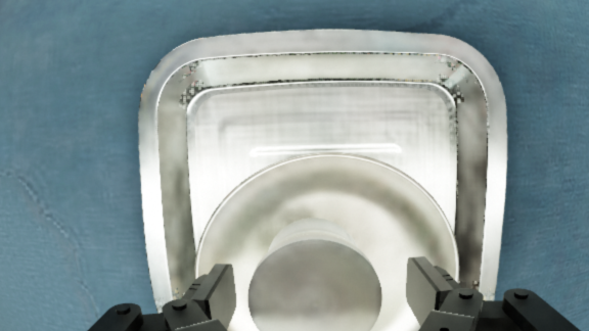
(1) TCP to the point at [355, 122], side/vertical/depth components, in millimeters? Digits only. Use signs: + is right and up and forward.
Solution: 18, 69, 34
(2) quick check: the point at [389, 177] left or right of the tool tip
Solution: right
(3) how much do we translate the arm in the plane normal to the approach direction to target the point at [243, 154]
Measure in millimeters. Digits only. Positive means right and up.
Solution: -38, 53
(4) Robot, how far up or down in your own frame do you need to shift to line up with the point at [389, 177], in millimeters? Digits only. Positive means up.
Solution: 42
